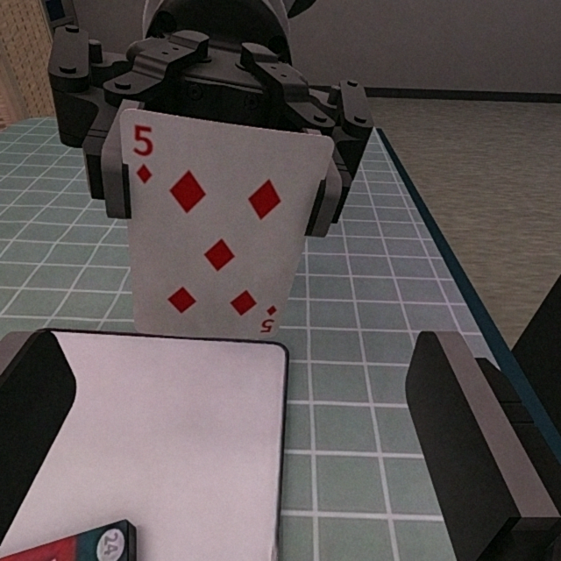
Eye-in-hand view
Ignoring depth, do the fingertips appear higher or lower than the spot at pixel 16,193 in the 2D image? lower
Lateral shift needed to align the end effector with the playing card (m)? left 0.008
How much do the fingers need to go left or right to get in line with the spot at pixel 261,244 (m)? right 0.003
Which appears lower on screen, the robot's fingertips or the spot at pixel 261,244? the robot's fingertips
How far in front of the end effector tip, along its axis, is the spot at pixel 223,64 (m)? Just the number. 0.133
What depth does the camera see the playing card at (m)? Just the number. 0.125
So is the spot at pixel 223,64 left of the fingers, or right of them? left
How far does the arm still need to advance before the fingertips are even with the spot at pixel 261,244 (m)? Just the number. 0.046
